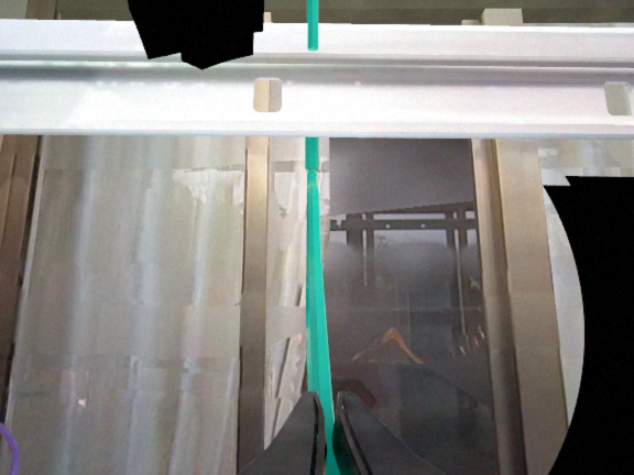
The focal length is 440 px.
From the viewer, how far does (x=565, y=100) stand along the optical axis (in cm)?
24.0

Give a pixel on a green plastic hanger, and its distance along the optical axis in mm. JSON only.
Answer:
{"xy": [317, 382], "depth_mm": 119}

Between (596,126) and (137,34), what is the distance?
243mm

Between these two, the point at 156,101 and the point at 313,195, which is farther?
the point at 156,101

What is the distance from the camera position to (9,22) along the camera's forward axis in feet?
0.737

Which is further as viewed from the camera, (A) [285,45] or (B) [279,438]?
(A) [285,45]

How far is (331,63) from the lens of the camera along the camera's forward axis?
0.778 ft

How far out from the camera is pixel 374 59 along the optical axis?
235 mm

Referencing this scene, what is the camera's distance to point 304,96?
0.233m

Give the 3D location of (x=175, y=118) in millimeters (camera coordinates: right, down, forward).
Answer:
(-74, -62, 227)

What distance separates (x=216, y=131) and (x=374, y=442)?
186 millimetres

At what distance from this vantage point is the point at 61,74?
229 millimetres

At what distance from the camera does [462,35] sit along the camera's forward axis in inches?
9.27

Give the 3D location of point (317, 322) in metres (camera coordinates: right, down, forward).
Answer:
(0.000, 0.027, 0.142)

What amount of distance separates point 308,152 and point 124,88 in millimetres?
103

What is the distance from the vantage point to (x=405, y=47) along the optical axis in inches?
9.16

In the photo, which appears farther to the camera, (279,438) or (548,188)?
(279,438)
